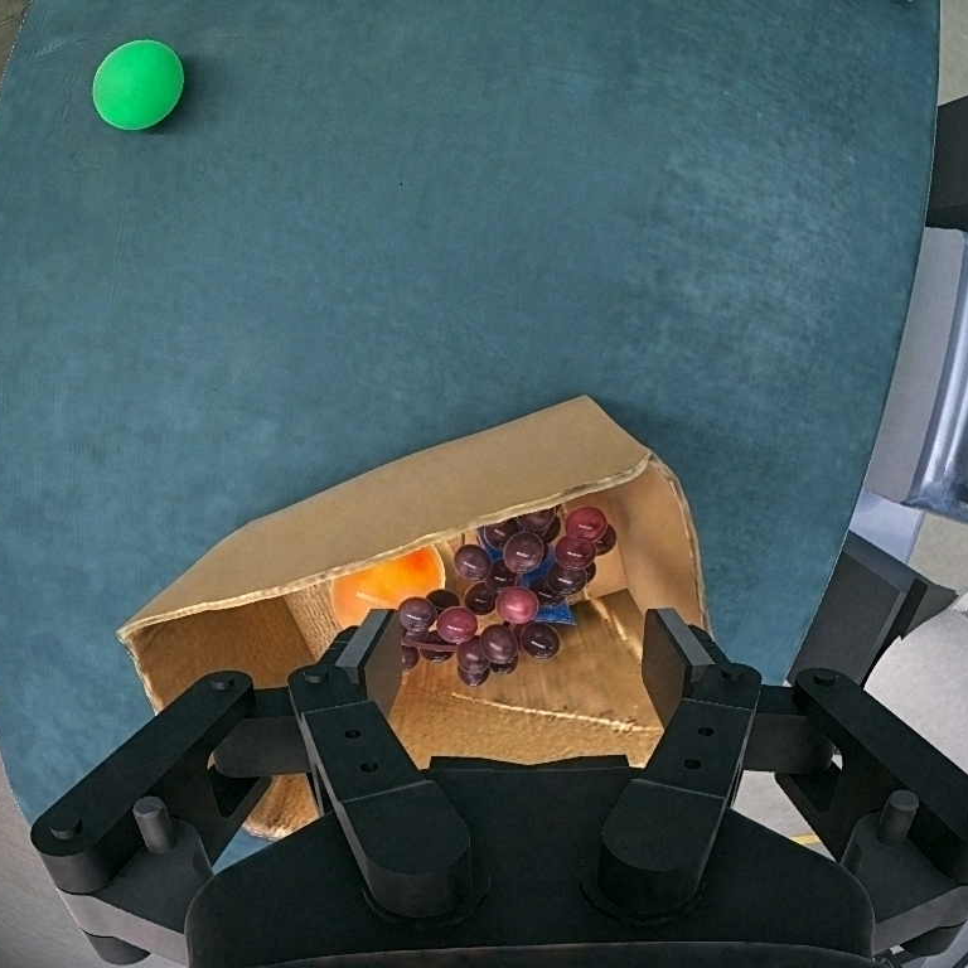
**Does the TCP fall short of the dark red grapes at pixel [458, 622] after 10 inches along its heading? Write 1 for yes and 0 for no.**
0

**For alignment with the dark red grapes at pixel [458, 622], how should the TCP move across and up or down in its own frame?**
Left 1.1 inches / down 1.7 inches

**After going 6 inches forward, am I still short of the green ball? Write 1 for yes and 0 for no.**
0

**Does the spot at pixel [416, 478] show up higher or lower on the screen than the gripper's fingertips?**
Higher

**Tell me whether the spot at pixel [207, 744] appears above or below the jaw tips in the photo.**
Below

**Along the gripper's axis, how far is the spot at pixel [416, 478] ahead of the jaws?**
~5.3 inches

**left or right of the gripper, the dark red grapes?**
Left

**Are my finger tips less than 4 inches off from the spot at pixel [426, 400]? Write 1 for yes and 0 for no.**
0

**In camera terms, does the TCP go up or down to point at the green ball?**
Up

